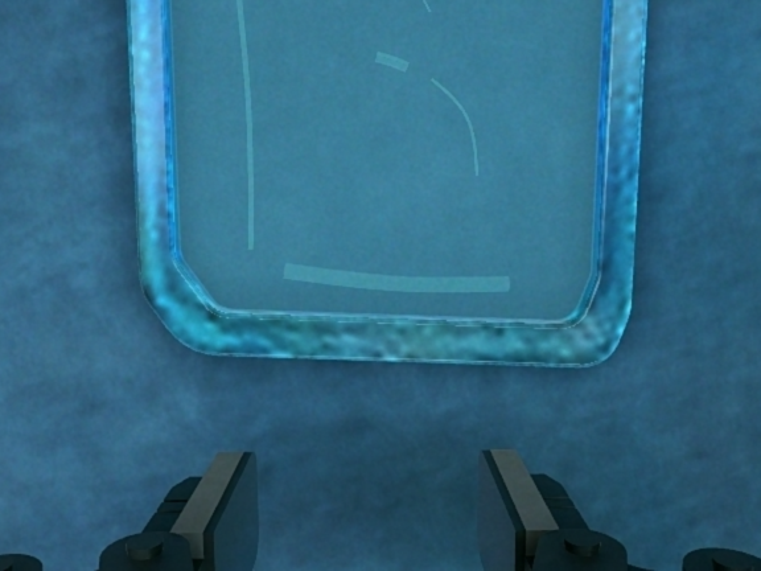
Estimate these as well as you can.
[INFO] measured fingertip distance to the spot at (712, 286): 10.1 cm
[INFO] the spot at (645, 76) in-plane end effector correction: right: 6.4 cm, up: 8.6 cm
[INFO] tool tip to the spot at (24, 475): 9.7 cm
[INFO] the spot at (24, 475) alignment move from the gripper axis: left: 8.6 cm, down: 1.1 cm
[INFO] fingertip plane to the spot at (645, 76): 4.4 cm
